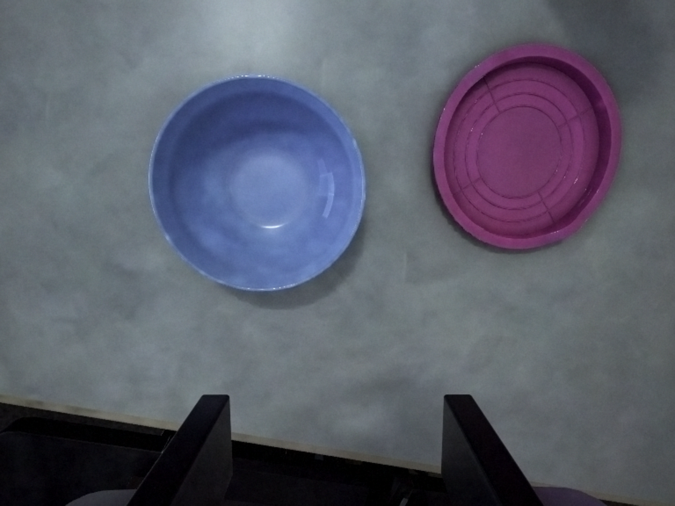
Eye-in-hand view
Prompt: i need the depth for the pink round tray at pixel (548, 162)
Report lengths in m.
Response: 0.353 m

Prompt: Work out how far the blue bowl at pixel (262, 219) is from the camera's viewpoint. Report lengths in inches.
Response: 13.2 in

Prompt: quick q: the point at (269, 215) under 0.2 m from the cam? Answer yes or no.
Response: no

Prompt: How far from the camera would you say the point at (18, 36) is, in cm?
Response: 29.3 cm

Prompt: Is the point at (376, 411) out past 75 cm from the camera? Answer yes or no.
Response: no

